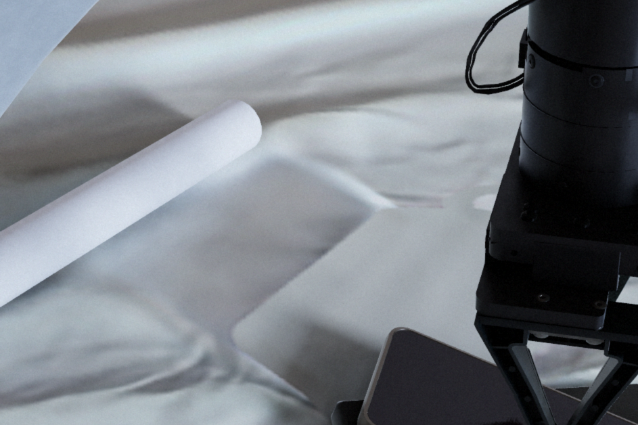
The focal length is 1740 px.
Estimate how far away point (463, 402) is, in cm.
73.4
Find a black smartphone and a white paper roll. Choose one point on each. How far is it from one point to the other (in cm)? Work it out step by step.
Black smartphone: at (471, 424), depth: about 72.5 cm
White paper roll: at (38, 243), depth: about 70.3 cm
Offset across the image: about 19.1 cm
Depth offset = 72.5 - 70.3 = 2.2 cm
Distance = sqrt(offset across the image^2 + depth offset^2) = sqrt(19.1^2 + 2.2^2) = 19.2 cm
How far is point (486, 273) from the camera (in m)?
0.631
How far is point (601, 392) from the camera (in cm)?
65.4
